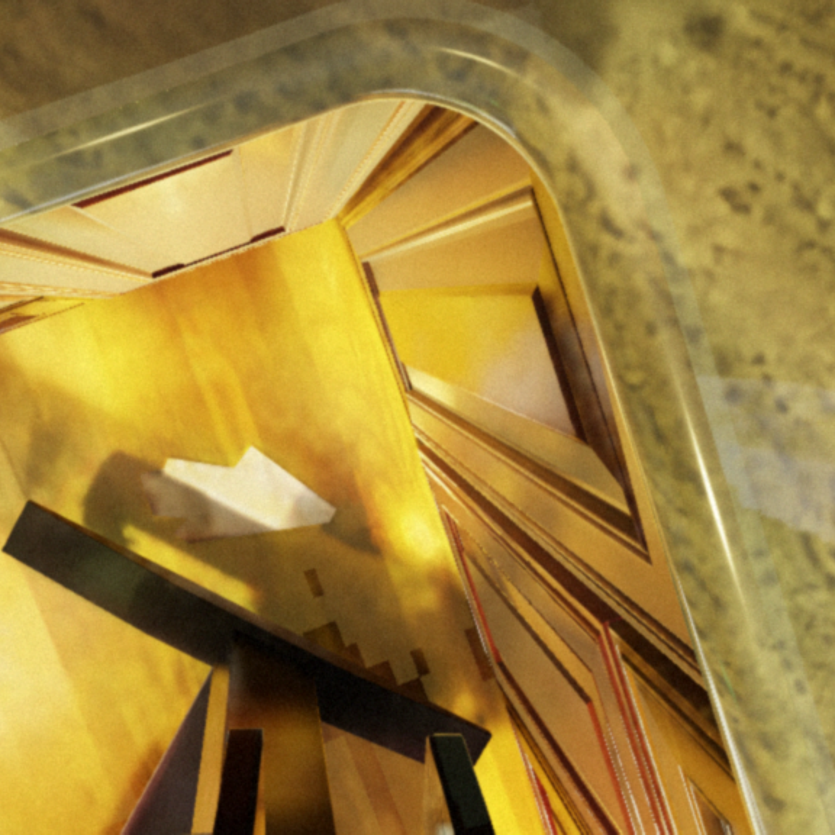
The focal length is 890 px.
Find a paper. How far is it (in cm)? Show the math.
Pixel: (181, 487)
Edges: (149, 505), (299, 482)
Size in pixels = √((299 − 149)² + (505 − 482)²) = 152 px
True size ≈ 20.2 cm
Distance from the camera = focal length × true size ÷ size in pixels = 890 × 20.2 ÷ 152 = 118.3 cm
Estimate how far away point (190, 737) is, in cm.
112.0
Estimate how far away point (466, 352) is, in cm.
60.2
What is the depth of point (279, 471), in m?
1.186
